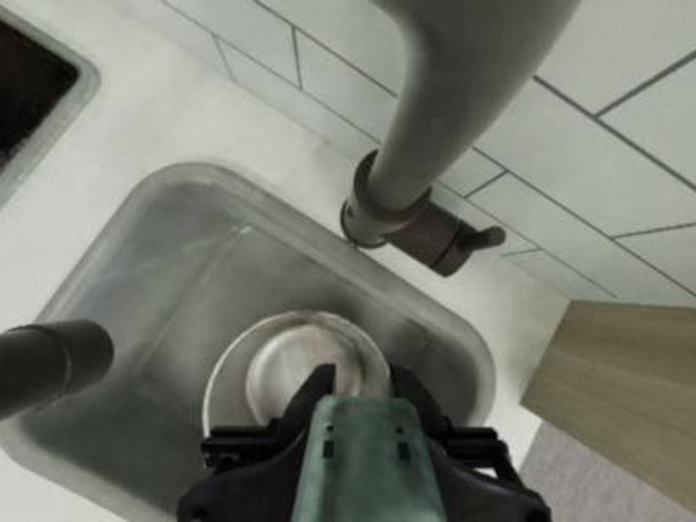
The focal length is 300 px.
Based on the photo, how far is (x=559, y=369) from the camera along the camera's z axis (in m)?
0.167

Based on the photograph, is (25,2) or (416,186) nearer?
(416,186)

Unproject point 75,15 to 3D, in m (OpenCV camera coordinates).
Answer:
(-0.157, -0.143, 0.180)

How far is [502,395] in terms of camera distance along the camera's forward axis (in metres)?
0.181

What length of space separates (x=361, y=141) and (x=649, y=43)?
0.382ft

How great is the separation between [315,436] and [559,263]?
15.4 centimetres

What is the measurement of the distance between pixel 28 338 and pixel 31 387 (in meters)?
0.012

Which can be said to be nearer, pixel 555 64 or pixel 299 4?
pixel 555 64

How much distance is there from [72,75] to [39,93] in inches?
0.76

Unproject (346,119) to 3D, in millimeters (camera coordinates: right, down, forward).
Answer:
(0, -70, 148)

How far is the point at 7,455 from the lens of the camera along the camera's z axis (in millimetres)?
160

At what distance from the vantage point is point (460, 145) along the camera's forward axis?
6.1 cm

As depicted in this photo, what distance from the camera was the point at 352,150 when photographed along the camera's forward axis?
174 mm

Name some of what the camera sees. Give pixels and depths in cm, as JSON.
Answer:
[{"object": "tap lever", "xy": [471, 240], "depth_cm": 11.8}]

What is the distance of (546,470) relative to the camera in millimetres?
817

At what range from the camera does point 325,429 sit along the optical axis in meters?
0.069

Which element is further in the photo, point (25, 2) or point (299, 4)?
point (25, 2)

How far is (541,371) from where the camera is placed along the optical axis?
0.178 m
